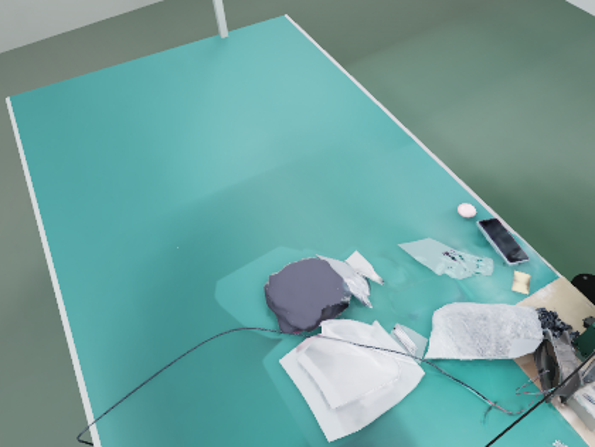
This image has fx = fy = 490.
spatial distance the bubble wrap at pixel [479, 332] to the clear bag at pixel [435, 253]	0.27 metres
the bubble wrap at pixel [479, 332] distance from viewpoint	1.15 metres
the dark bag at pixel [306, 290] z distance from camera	1.25 metres
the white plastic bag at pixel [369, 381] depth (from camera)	1.11 metres
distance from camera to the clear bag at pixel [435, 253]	1.34 metres
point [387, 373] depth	1.12 metres
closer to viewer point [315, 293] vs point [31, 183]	point [315, 293]
